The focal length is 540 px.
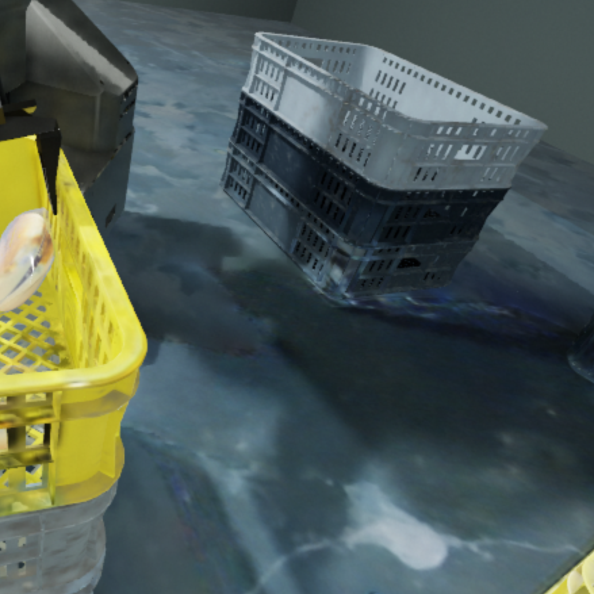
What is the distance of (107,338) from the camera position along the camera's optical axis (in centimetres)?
39.9

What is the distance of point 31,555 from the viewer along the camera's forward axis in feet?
1.341

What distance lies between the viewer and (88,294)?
17.52 inches

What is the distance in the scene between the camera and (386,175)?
3.903ft

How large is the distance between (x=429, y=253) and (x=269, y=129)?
0.499m

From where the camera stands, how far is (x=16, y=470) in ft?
1.149

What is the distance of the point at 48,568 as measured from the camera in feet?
1.462

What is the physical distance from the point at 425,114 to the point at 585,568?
3.864ft

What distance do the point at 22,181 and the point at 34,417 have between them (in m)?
0.400

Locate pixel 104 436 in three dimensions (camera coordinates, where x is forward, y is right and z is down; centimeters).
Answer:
(38.7, -15.1, 10.9)

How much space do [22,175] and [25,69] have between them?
1.362 feet

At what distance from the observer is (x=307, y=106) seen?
134.4 centimetres

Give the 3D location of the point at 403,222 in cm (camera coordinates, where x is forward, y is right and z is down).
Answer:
(129.3, 20.1, -14.7)

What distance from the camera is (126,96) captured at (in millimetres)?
1040
